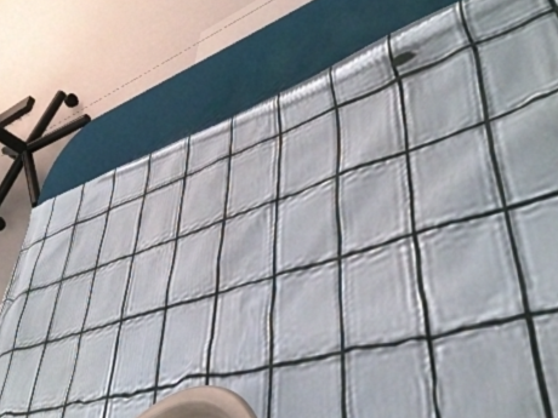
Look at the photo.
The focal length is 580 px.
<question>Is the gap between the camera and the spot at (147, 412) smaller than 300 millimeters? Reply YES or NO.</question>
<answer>YES.</answer>
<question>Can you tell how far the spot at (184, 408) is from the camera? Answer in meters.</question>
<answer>0.214 meters.</answer>
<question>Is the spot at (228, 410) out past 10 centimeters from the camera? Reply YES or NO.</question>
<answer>YES.</answer>
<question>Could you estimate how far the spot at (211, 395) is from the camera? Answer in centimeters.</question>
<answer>20.2 centimeters.</answer>
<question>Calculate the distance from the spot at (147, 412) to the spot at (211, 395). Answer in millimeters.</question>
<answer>42 millimeters.</answer>
